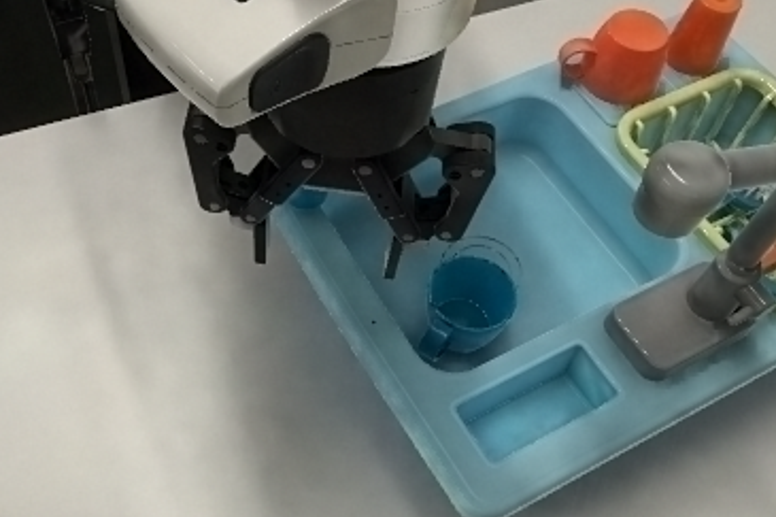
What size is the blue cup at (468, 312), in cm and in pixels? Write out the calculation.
True span ≈ 6.4 cm
Opposite edges: (463, 353), (476, 257)
Span in pixels = √((476 − 463)² + (353 − 257)²) = 97 px
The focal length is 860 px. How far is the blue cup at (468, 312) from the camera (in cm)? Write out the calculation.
Distance from the camera = focal length × true span / span in pixels = 860 × 6.4 / 97 = 56.7 cm
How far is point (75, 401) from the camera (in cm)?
59.8
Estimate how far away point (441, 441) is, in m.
0.49
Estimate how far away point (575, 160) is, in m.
0.63
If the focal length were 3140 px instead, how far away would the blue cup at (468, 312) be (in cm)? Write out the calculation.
Distance from the camera = focal length × true span / span in pixels = 3140 × 6.4 / 97 = 207.2 cm
